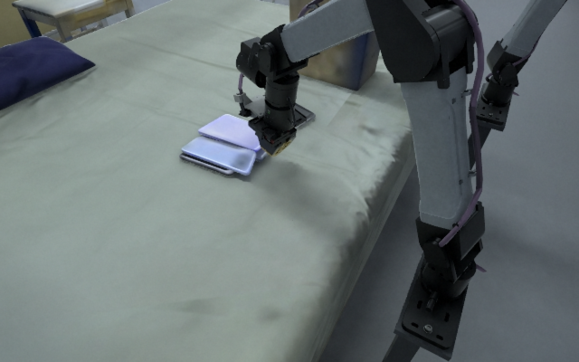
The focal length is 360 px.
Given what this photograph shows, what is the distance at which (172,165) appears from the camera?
0.79 metres

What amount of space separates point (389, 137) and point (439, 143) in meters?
0.46

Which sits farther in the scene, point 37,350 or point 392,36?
point 37,350

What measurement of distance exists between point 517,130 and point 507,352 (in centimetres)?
109.9

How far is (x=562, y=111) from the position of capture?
1.78 meters

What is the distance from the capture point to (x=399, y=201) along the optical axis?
1.33 metres

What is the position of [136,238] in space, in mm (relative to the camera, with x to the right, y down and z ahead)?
(-277, 104, 646)

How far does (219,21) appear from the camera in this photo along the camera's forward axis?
139.3 cm

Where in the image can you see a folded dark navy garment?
(16, 71)

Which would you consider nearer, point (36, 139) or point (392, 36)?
point (392, 36)

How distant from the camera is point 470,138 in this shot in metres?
1.03

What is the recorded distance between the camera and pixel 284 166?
0.79 m

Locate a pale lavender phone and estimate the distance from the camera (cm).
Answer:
[245, 138], 82.6 cm

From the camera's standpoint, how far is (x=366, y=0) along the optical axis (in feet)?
1.25

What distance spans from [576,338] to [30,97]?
5.375 ft

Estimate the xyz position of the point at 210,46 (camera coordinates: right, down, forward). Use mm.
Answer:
(-269, -456, 1214)

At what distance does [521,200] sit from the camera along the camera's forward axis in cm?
134.1

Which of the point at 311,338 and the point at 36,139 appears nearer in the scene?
the point at 311,338

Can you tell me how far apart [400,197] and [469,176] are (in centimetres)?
92.6
